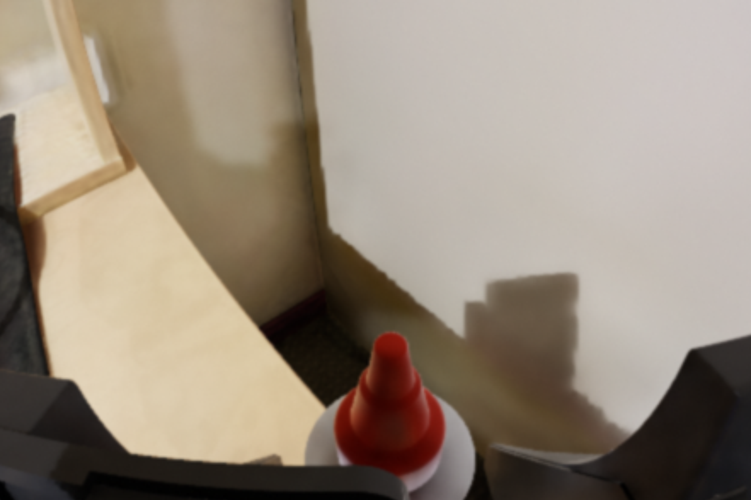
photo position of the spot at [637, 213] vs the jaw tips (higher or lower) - higher
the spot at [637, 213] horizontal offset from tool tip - right: 24.7 cm
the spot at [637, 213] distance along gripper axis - 26.3 cm
